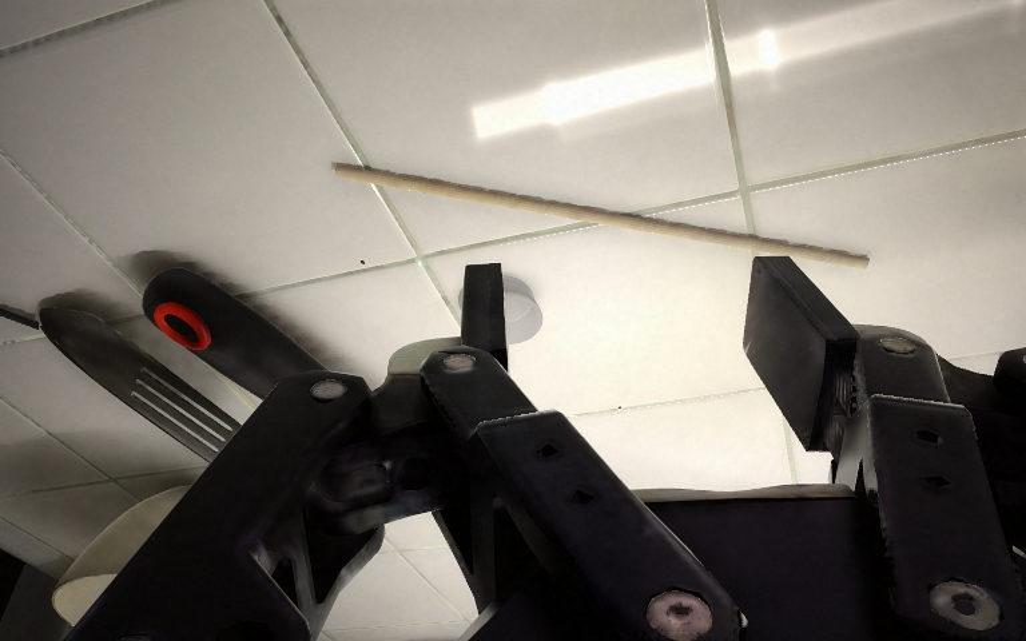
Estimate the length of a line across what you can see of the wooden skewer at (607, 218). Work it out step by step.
True size ≈ 18.0 cm
Edges: (335, 170), (868, 264)
Size in the image = sqrt((868 - 335)^2 + (264 - 170)^2) = 541 px
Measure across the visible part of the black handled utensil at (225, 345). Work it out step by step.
True size ≈ 2.8 cm
Edges: (211, 366), (251, 308)
Size in the image = sqrt((251 - 211)^2 + (366 - 308)^2) = 70 px
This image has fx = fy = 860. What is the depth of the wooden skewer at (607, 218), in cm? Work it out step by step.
Distance from the camera = focal length * true size / size in the image = 860 * 18.0 / 541 = 28.6 cm
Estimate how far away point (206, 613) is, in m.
0.082
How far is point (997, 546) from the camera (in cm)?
8.2
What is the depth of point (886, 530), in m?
0.085
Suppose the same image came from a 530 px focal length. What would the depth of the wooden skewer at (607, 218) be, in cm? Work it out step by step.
Distance from the camera = focal length * true size / size in the image = 530 * 18.0 / 541 = 17.6 cm
